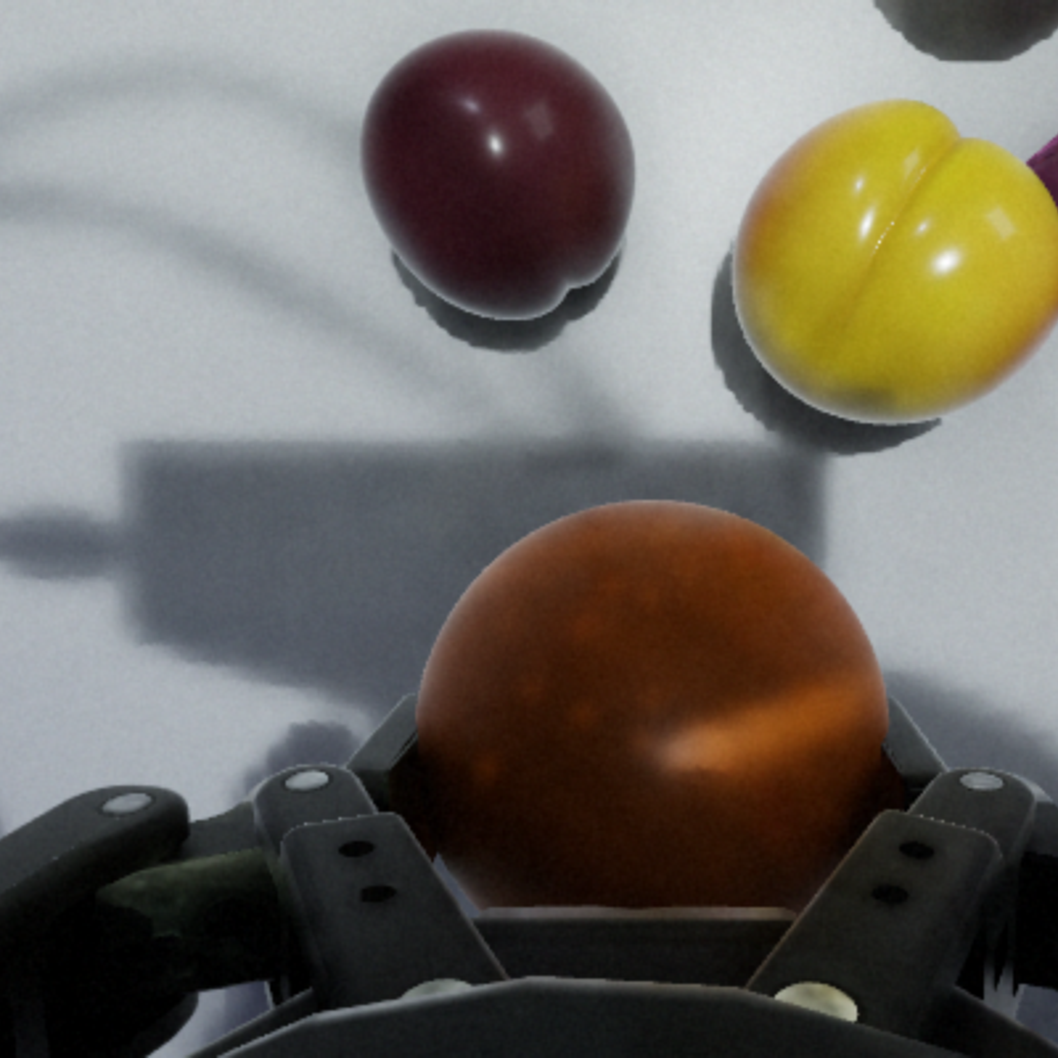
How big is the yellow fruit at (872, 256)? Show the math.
Physical size ≈ 5.8 cm
Opposite edges: (755, 188), (1036, 351)
Size in pixels = √((1036 − 755)² + (351 − 188)²) = 325 px
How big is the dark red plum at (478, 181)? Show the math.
Physical size ≈ 5.0 cm
Opposite edges: (389, 245), (607, 90)
Size in pixels = √((607 − 389)² + (245 − 90)²) = 267 px
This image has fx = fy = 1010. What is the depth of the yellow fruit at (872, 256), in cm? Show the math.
Distance = focal length × physical size / size in pixels = 1010 × 5.8 / 325 = 18.0 cm
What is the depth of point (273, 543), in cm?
23.3
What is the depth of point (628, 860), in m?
0.123
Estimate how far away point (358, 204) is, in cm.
22.2
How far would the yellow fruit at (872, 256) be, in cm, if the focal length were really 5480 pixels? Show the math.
Distance = focal length × physical size / size in pixels = 5480 × 5.8 / 325 = 97.8 cm
